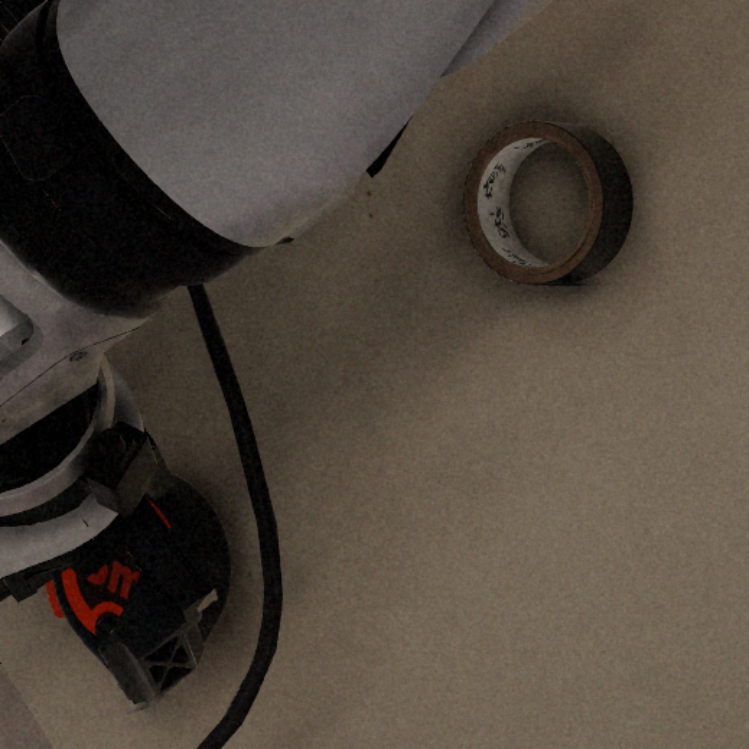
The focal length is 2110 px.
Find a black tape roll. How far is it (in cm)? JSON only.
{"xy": [599, 241], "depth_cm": 59.7}
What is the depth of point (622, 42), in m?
0.608
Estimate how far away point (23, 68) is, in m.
0.409
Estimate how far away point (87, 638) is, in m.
0.683
